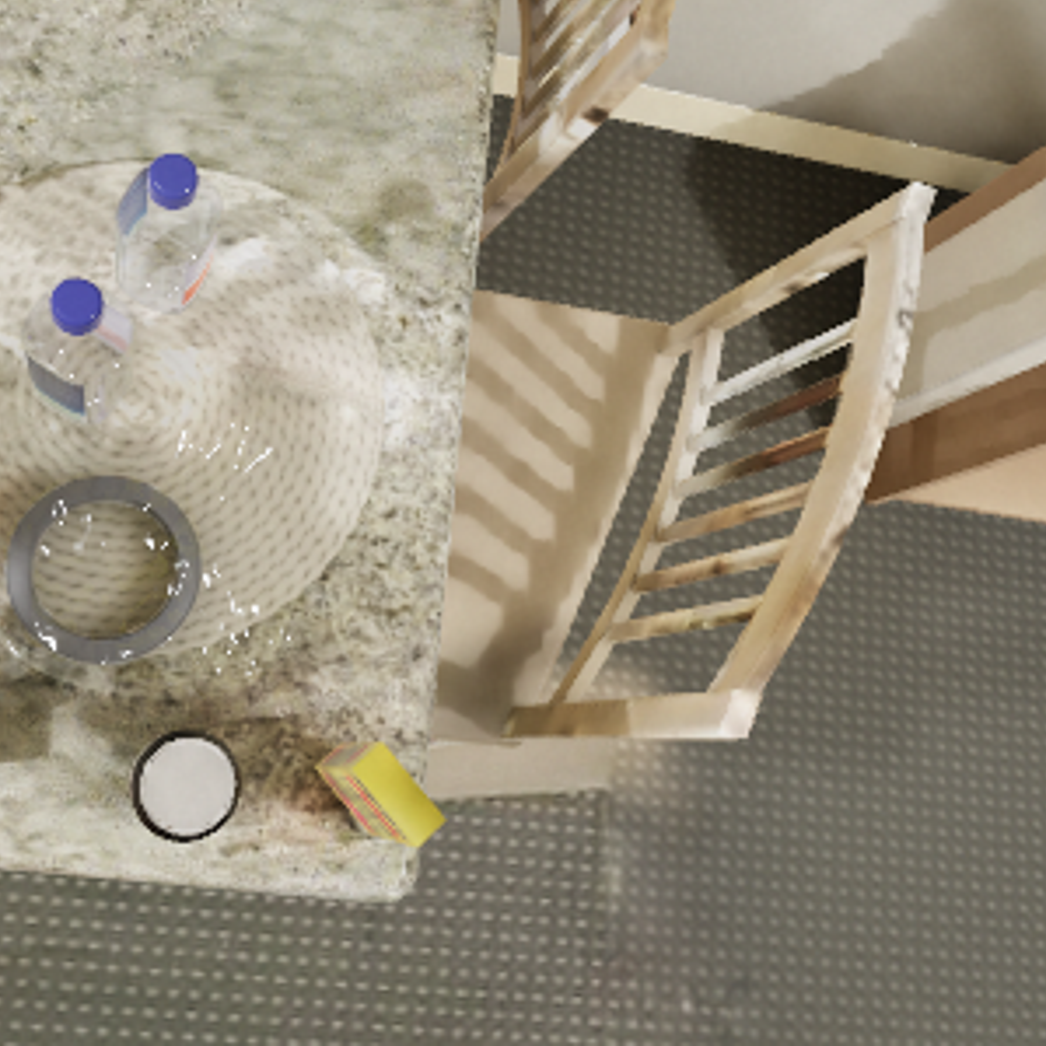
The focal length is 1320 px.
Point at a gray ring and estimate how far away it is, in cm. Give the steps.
Pixel: (141, 589)
Edges: (122, 458), (159, 698)
Apparent size = sqrt((159 - 122)^2 + (698 - 458)^2) = 243 px
True size: about 16.4 cm
Distance from the camera = focal length * true size / apparent size = 1320 * 16.4 / 243 = 89.1 cm
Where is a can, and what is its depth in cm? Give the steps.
Pixel: (187, 771)
Edges: (143, 825), (223, 745)
Apparent size = sqrt((223 - 143)^2 + (825 - 745)^2) = 113 px
True size: about 6.4 cm
Distance from the camera = focal length * true size / apparent size = 1320 * 6.4 / 113 = 74.8 cm
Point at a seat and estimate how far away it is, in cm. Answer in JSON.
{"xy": [519, 456], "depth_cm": 131.7}
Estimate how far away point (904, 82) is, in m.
2.042
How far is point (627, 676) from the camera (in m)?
1.996
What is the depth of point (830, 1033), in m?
1.931
